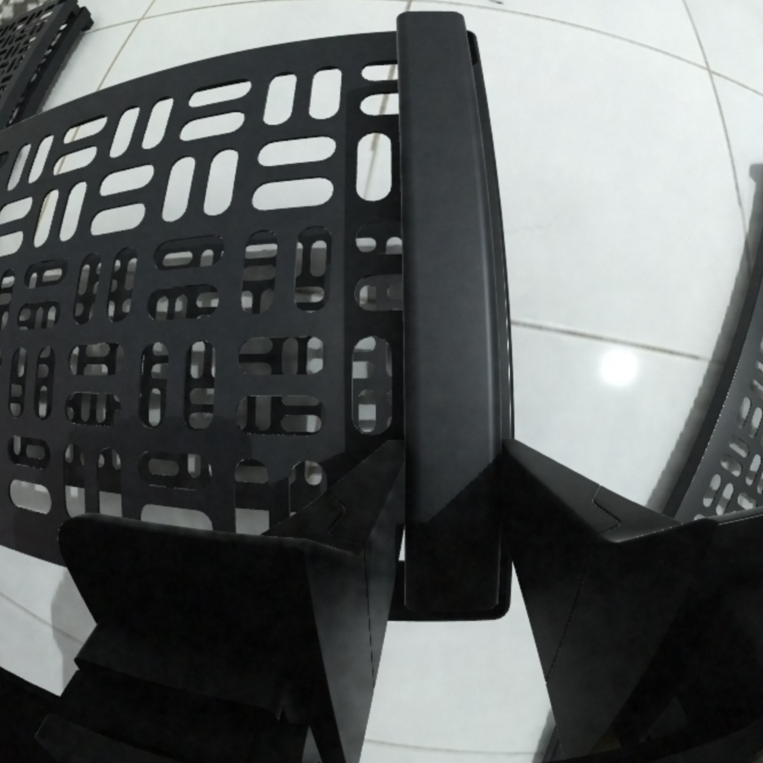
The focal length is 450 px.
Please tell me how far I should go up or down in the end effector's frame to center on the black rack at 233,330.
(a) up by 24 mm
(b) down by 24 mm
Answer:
a
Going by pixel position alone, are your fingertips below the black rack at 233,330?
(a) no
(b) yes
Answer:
b
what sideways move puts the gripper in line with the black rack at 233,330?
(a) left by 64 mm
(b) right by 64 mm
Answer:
a
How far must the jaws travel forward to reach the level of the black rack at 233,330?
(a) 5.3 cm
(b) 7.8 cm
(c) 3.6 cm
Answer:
c
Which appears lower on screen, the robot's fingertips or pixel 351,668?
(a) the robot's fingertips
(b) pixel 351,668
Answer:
b
